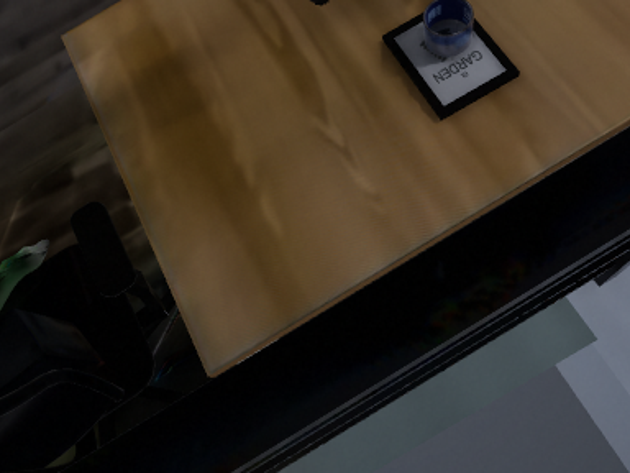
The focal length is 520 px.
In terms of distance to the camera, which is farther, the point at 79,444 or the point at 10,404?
the point at 79,444

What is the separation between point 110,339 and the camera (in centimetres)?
125.7

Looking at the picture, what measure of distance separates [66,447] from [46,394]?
0.189m

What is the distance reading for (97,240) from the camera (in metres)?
1.151

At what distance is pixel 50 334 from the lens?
1.134 m

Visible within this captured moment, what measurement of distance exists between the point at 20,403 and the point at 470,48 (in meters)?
0.928

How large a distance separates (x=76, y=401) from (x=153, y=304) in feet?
0.887

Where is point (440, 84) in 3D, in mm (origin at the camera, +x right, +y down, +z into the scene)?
(217, -261, 881)

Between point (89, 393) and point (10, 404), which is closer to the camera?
point (10, 404)

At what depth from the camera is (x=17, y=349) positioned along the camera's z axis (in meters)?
1.240

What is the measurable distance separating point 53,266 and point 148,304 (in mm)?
297

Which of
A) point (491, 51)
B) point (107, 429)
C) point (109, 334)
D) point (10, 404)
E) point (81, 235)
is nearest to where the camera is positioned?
point (10, 404)

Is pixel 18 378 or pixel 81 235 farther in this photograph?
pixel 81 235

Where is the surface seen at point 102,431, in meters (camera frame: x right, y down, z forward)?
(-0.584, 0.538, 1.493)

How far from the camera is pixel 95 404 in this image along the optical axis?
1.109m

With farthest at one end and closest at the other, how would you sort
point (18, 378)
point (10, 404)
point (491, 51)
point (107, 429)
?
point (107, 429), point (18, 378), point (491, 51), point (10, 404)

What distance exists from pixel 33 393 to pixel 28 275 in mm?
583

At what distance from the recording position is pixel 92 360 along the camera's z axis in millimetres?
1180

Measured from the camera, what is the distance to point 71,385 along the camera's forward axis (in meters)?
1.047

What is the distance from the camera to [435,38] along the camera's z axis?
85.7 cm

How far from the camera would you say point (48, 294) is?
1.338 metres

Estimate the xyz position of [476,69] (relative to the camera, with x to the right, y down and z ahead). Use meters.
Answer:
(0.278, -0.286, 0.873)

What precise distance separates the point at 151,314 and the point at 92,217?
0.972 feet
